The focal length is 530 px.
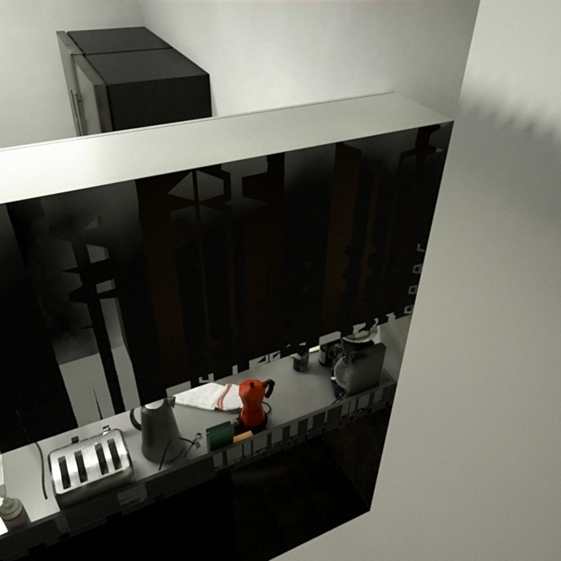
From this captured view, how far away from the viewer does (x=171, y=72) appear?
3.48 metres

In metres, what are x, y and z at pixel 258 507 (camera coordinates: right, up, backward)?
(-0.119, -1.253, -2.952)

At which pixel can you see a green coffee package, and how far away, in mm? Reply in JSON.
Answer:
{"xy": [216, 432], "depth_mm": 2004}

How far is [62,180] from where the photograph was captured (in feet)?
4.14

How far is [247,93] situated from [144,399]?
6.388 feet

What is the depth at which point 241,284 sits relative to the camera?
5.289 feet

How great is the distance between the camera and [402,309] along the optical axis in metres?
2.05

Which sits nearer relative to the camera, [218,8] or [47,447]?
[47,447]

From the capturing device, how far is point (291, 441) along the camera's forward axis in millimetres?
2210

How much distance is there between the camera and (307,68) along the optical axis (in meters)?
2.34

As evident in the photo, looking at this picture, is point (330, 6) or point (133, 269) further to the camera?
point (330, 6)

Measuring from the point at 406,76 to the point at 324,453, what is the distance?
226.5 cm

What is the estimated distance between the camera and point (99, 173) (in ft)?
4.25

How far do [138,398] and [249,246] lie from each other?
0.62 meters

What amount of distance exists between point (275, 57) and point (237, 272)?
1461mm

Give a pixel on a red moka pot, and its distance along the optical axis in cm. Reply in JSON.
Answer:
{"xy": [251, 411], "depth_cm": 216.0}

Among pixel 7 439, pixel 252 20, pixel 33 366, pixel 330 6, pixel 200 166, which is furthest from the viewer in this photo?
pixel 252 20

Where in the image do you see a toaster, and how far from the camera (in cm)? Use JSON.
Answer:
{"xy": [92, 456], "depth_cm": 192.6}

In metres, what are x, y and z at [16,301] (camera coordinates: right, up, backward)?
(-0.648, -0.050, -1.310)

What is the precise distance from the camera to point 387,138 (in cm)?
155.7
